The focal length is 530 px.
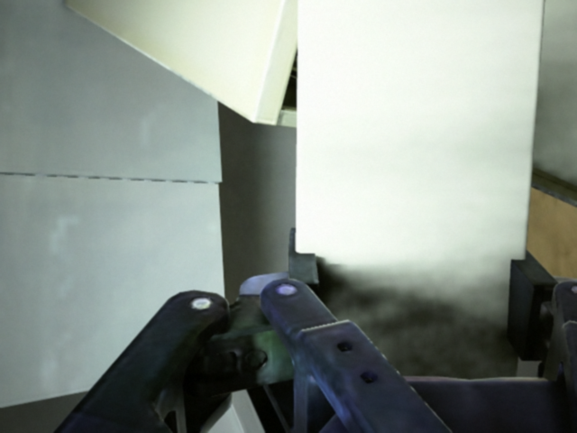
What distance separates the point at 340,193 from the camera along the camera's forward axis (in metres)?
0.141

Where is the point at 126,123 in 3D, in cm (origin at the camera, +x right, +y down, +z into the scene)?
(-31.1, -17.9, 101.1)

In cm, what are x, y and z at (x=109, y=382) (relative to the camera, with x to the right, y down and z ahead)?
(-3.0, 2.8, 8.9)

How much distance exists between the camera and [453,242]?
14.1 cm

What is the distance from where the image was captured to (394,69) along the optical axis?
0.135m

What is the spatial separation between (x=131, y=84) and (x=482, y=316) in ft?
3.260

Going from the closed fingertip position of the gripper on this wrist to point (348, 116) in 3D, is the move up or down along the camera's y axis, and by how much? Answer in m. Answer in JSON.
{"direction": "up", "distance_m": 0.038}

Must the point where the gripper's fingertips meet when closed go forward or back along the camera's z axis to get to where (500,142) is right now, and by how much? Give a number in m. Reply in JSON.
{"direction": "back", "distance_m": 0.032}

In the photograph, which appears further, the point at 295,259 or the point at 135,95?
the point at 135,95

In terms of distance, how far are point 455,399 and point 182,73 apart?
20.89 inches

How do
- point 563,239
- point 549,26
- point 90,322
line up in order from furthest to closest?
point 563,239 → point 90,322 → point 549,26

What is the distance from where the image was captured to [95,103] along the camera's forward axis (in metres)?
0.978

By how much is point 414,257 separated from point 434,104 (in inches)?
1.60

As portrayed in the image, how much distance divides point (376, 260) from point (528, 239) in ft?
3.356

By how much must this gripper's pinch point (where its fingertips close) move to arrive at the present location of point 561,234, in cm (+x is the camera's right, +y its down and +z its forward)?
(48.7, 2.1, 83.7)

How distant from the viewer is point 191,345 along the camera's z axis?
0.331 feet

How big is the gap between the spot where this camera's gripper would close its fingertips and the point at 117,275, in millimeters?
879

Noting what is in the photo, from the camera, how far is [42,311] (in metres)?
0.887

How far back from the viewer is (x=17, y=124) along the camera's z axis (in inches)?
35.17

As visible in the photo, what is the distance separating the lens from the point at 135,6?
67.7 cm

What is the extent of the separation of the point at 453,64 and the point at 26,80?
940 mm

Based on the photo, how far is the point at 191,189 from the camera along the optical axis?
108.0 cm

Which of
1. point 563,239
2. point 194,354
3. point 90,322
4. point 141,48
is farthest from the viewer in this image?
point 563,239

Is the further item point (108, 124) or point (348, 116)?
point (108, 124)

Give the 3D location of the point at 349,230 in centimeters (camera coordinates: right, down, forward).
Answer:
(1.6, 0.4, 14.2)

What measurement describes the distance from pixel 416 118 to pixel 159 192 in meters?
0.945

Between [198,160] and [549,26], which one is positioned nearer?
[549,26]
